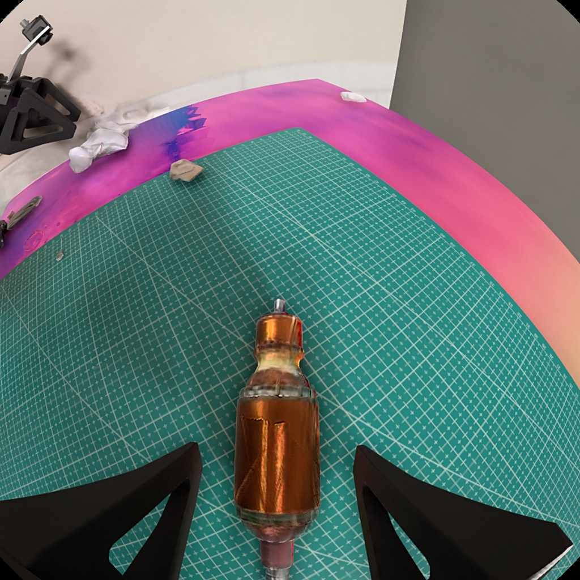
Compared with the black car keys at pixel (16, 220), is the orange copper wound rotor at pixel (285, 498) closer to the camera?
yes
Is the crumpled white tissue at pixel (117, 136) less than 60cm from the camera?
yes
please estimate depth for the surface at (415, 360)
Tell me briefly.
Around 12.4cm.
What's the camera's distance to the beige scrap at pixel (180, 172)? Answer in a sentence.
That's 19.6cm.
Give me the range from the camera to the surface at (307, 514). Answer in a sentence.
The surface at (307, 514) sits about 6.8cm away.
